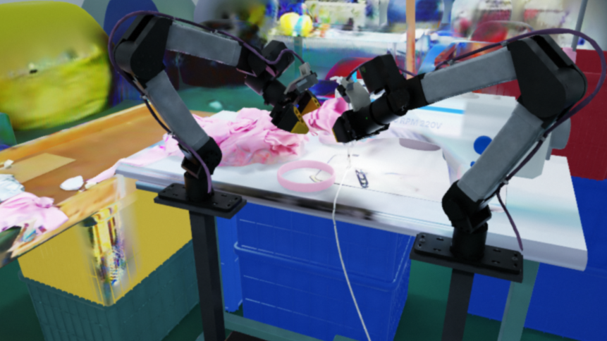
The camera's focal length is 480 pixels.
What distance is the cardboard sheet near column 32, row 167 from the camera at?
5.2 feet
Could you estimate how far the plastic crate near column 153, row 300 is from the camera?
5.5 feet
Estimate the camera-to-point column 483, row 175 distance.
2.7 feet
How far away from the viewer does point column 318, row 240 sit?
5.1 feet
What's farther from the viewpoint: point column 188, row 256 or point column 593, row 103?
point column 188, row 256
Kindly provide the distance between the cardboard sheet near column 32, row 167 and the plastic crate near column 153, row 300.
2.0 feet
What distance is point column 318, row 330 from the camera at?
5.7 feet
